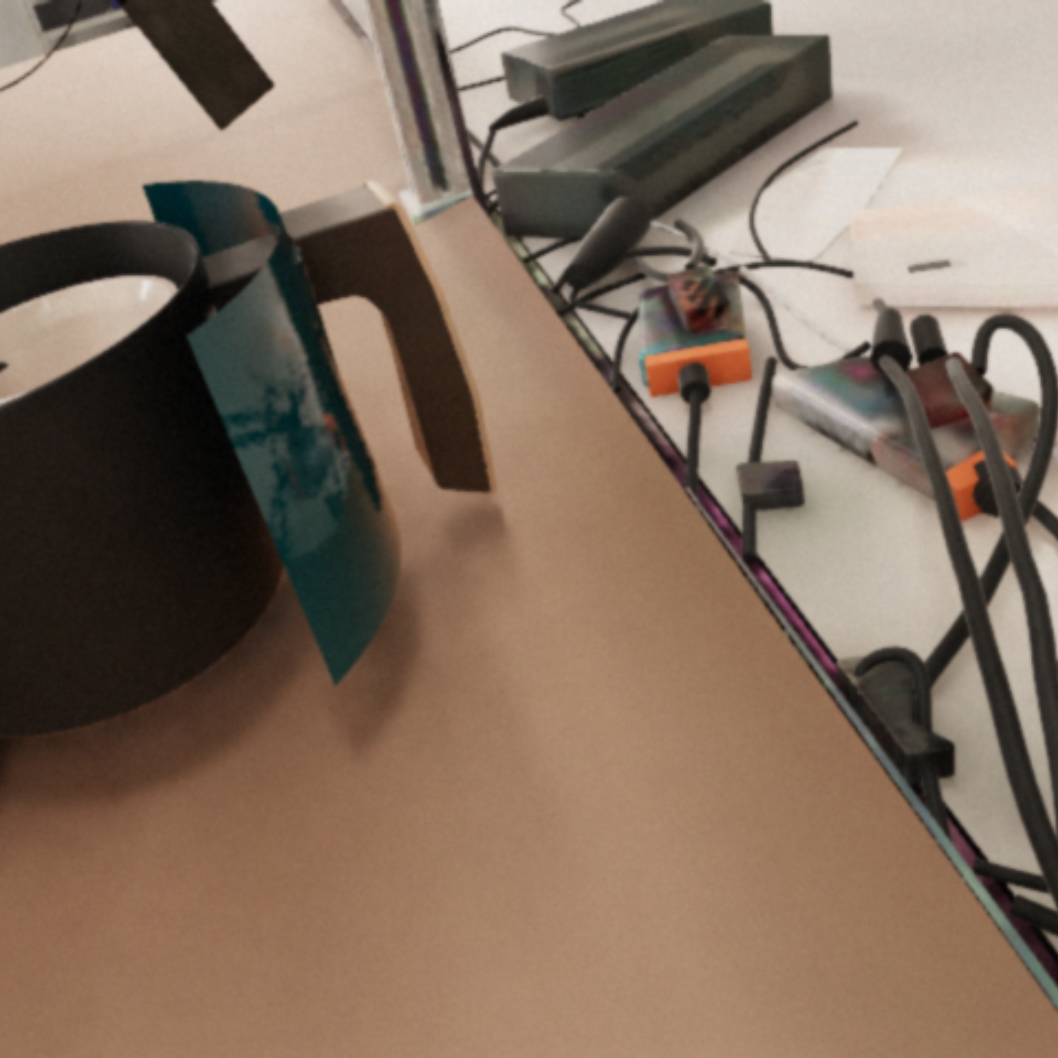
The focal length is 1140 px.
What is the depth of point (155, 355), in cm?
32.9
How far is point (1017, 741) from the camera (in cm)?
23.8
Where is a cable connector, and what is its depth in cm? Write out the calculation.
Position in the image: (783, 483)
Endpoints: (738, 487), (801, 483)
Span in the image = sqrt((801 - 738)**2 + (487 - 483)**2) = 63 px
Actual span ~ 2.3 cm
Distance = focal length * actual span / span in the image = 1140 * 2.3 / 63 = 41.6 cm
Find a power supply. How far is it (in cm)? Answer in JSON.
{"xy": [726, 120], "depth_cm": 73.3}
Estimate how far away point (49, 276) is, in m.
0.448
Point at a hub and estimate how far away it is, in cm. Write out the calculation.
Position in the image: (713, 303)
Endpoints: (639, 336), (744, 321)
Span in the image = sqrt((744 - 639)**2 + (336 - 321)**2) = 106 px
Actual span ~ 4.9 cm
Distance = focal length * actual span / span in the image = 1140 * 4.9 / 106 = 52.7 cm
